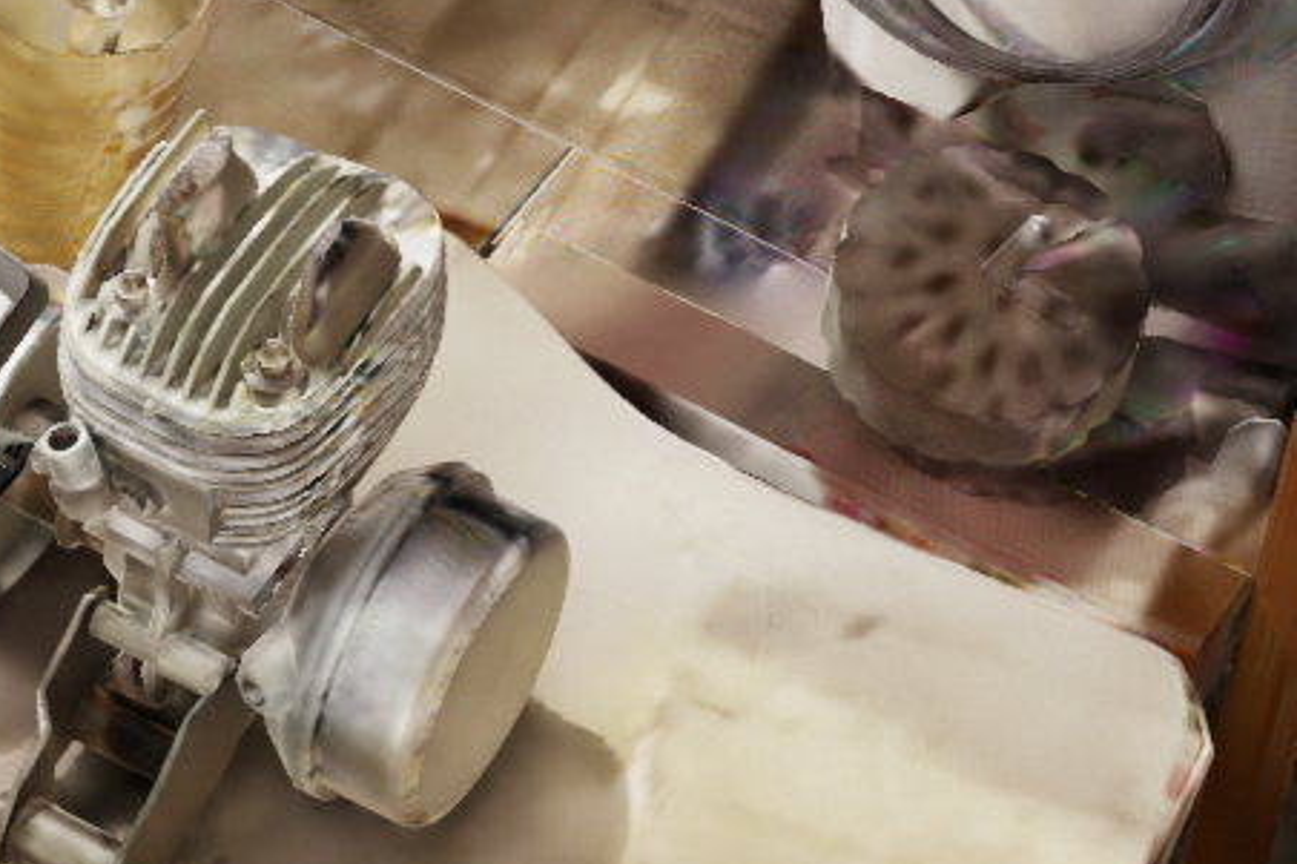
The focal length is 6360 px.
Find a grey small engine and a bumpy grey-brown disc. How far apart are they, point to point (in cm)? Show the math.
Grey small engine: at (253, 566), depth ~ 227.9 cm
Bumpy grey-brown disc: at (1000, 351), depth ~ 255.0 cm
Gap in the image plane ~ 30.5 cm
Depth gap = 255.0 - 227.9 = 27.1 cm
Distance = sqrt(gap in the image plane**2 + depth gap**2) = sqrt(30.5**2 + 27.1**2) = 40.8 cm
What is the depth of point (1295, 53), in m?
2.564
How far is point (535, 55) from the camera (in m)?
2.722
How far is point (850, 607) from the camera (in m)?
2.449
